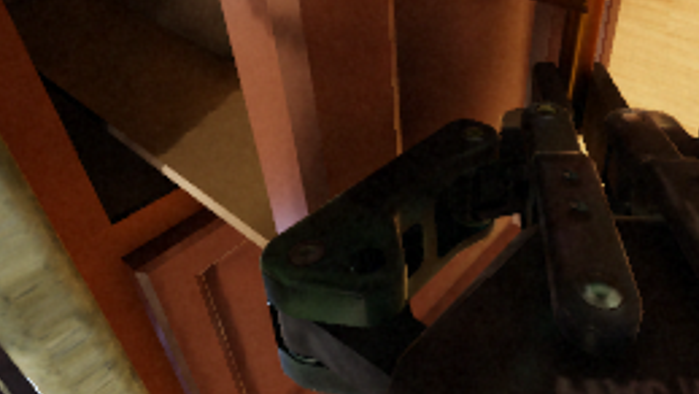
farther from camera (the spot at [360, 168] vs the spot at [592, 176]):
spot at [360, 168]
depth reading for the spot at [411, 95] (centimeters):
15.0
the spot at [117, 192] z distance from camera (centimeters):
36.2
far object the spot at [667, 122] vs the spot at [306, 249]:
spot at [667, 122]
line length the spot at [592, 176] to the spot at [411, 95] (centimeters):
7.1
depth to the spot at [268, 36] (centimeters):
10.5
line length the spot at [667, 122] to the spot at [117, 192] (centimeters):
32.2
the spot at [306, 249]–the spot at [268, 36] distance (centimeters):
4.3
